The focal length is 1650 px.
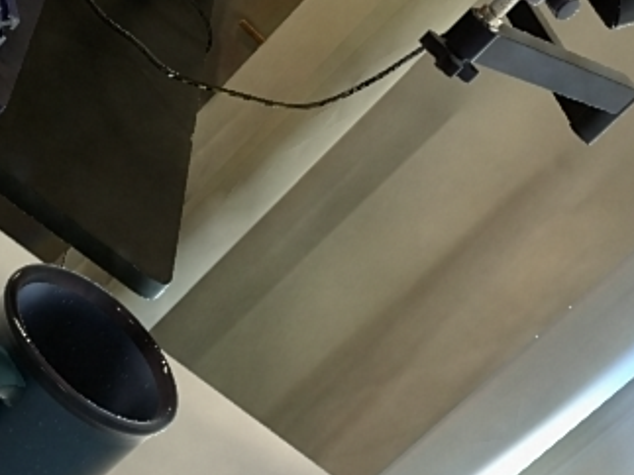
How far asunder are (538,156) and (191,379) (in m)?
0.736

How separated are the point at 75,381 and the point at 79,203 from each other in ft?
0.793

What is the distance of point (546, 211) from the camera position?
159.2 cm

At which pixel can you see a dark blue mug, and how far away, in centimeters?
(2,421), 74.9 centimeters

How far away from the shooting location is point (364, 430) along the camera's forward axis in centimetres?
160.2

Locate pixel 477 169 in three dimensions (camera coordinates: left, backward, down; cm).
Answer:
(-17.2, -178.7, -7.3)

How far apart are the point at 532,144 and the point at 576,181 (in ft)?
0.466

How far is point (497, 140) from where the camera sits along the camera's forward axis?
70.70 inches

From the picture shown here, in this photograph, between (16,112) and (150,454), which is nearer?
(150,454)

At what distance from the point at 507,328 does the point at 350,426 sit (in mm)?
216

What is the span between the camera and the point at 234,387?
1950 millimetres

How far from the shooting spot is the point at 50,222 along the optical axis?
103.4 centimetres

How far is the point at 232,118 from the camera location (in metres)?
2.358

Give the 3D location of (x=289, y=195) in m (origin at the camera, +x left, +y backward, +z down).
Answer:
(0.037, -2.246, -0.057)

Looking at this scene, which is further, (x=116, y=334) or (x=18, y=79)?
(x=18, y=79)

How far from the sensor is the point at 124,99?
4.052 ft

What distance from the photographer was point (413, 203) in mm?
1873
